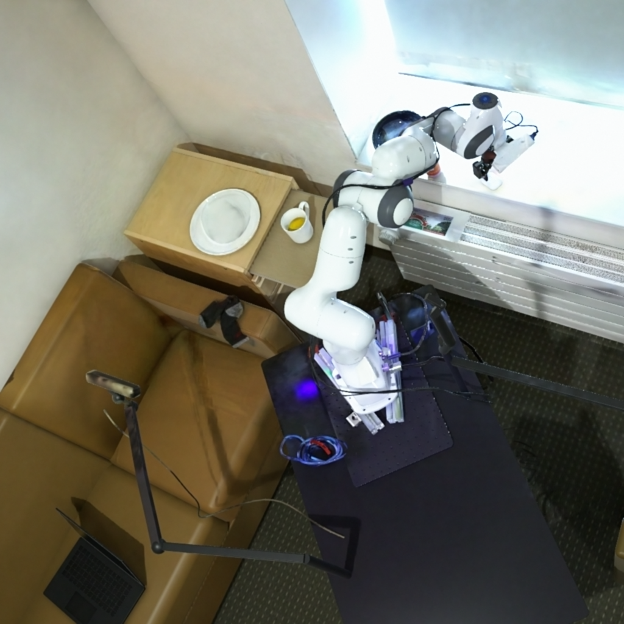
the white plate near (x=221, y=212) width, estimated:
0.26 m
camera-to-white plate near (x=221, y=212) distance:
2.80 m
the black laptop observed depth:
2.67 m
